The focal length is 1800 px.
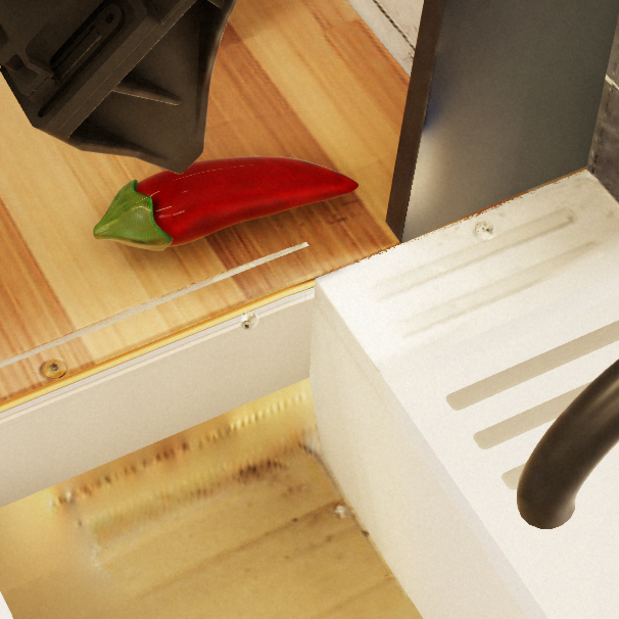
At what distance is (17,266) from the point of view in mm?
653

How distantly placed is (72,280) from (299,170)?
0.092 m

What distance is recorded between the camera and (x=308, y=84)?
0.714 metres

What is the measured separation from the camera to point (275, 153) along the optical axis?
0.690m

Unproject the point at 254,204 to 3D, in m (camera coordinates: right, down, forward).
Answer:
(-0.020, -0.038, 0.654)

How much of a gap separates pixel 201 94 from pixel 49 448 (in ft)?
0.491

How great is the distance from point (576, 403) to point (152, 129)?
0.189 m

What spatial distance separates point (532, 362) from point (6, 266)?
0.631 ft

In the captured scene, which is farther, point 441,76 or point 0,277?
point 0,277

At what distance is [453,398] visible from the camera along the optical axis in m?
0.620

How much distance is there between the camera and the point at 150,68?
22.21 inches

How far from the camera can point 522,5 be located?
59.8 centimetres

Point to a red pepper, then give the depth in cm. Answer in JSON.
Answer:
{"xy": [160, 200], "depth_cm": 64.0}

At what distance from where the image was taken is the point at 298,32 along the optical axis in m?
0.732

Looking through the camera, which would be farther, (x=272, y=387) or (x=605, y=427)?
(x=272, y=387)

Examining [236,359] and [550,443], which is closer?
[550,443]

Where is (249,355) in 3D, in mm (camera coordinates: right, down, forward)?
(-22, 17, 670)

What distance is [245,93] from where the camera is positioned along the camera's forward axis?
2.329 ft
